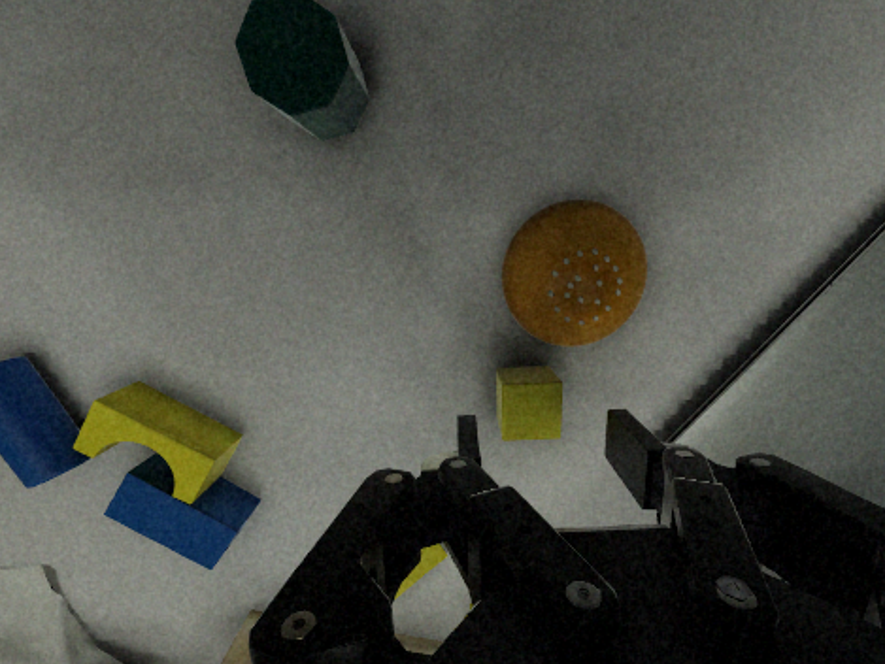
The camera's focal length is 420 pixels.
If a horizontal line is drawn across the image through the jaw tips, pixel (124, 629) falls below it.
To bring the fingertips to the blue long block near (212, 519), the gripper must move 15.9 centimeters left, 6.2 centimeters down and 3.0 centimeters forward.
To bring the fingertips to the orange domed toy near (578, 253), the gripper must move 2.2 centimeters right, 7.0 centimeters up and 4.0 centimeters forward.
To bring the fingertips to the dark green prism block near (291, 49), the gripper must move 9.2 centimeters left, 14.1 centimeters up and 2.1 centimeters forward.
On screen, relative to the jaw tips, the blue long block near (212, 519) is lower.
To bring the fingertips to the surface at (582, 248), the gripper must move 2.4 centimeters right, 7.2 centimeters up and 4.1 centimeters forward.
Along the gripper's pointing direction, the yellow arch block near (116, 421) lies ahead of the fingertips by 3.1 centimeters.
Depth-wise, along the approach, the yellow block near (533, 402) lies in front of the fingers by 3.1 centimeters.
